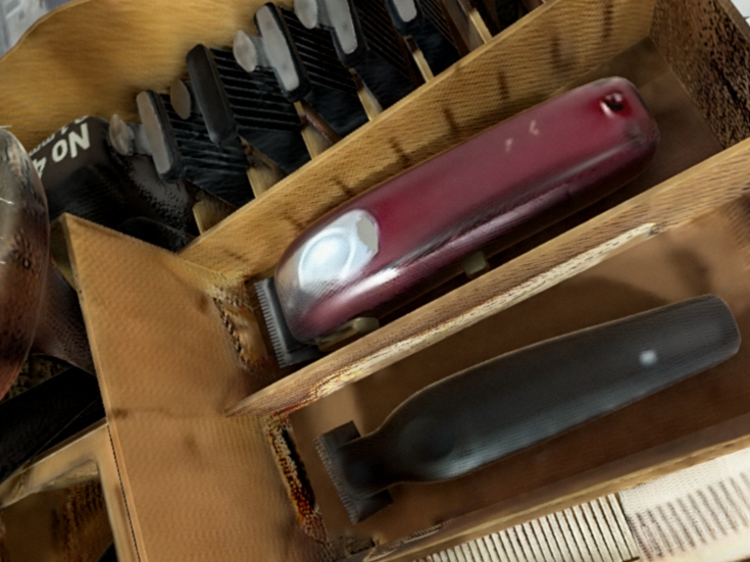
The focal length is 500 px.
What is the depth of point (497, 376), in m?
0.176
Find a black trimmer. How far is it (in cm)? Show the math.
Location: (455, 443)
Opposite edges: (331, 481), (729, 308)
Apparent span = √((729 − 331)² + (481 − 308)²) = 434 px
True span ≈ 15.3 cm
Depth = focal length × true span ÷ apparent span = 500 × 15.3 ÷ 434 = 17.6 cm
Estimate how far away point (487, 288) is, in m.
0.180
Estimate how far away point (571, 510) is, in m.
0.202
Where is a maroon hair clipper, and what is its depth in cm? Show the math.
Location: (370, 264)
Opposite edges: (265, 317), (649, 111)
Apparent span = √((649 − 265)² + (317 − 111)²) = 436 px
True span ≈ 17.5 cm
Depth = focal length × true span ÷ apparent span = 500 × 17.5 ÷ 436 = 20.1 cm
